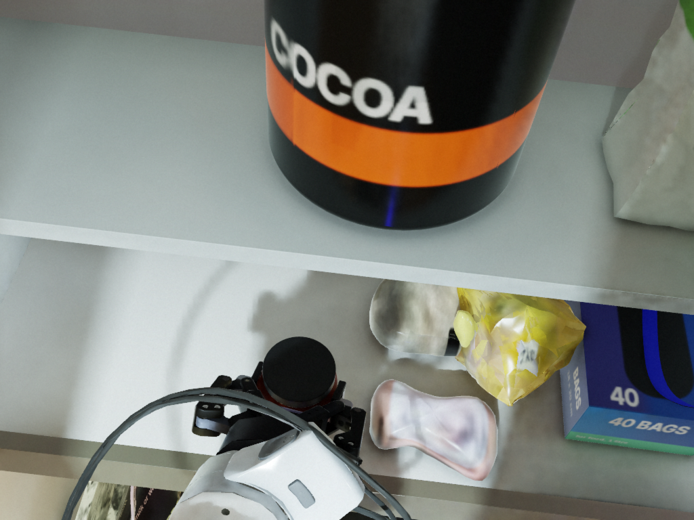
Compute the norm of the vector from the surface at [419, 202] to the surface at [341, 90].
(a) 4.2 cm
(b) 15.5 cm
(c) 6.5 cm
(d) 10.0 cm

(d) 10.0 cm

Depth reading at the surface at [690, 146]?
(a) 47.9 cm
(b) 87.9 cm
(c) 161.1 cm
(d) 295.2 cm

(a) 47.9 cm

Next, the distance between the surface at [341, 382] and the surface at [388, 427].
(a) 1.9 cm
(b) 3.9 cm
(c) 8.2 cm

(c) 8.2 cm

